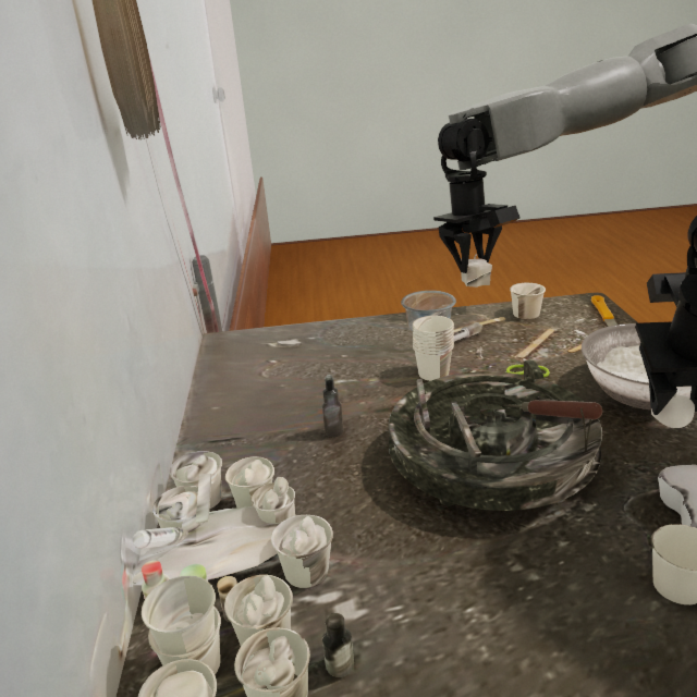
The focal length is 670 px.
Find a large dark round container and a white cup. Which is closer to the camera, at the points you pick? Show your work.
Large dark round container: pixel (428, 441), depth ≈ 75.4 cm
White cup: pixel (183, 616), depth ≈ 58.5 cm
Depths: 58.5 < 75.4
Closer to the camera: white cup
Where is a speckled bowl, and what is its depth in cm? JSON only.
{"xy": [618, 383], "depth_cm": 87.0}
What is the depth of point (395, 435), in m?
0.783
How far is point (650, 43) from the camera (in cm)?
113.8
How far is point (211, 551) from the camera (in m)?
0.668
